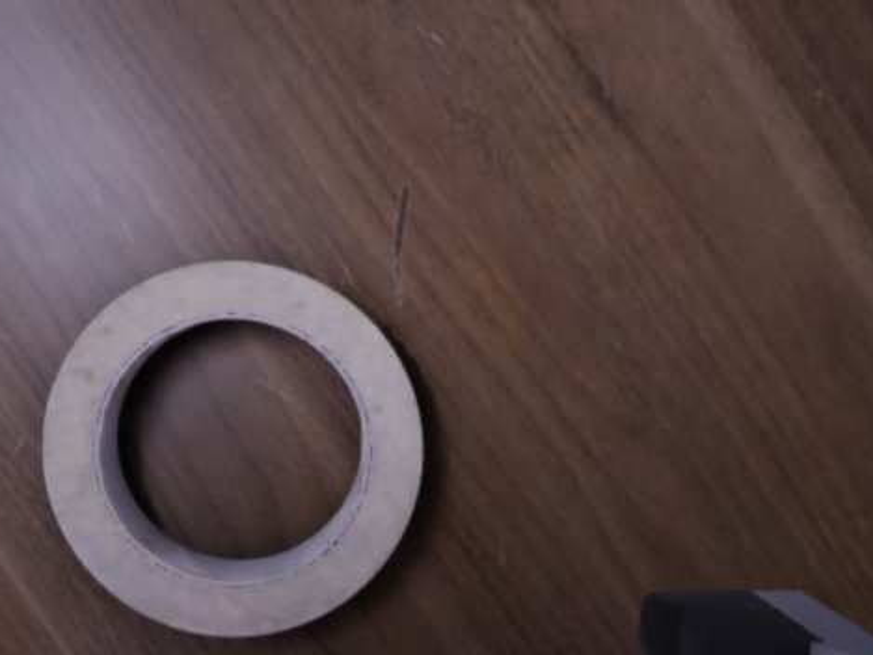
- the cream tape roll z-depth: 29 cm
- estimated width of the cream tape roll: 11 cm
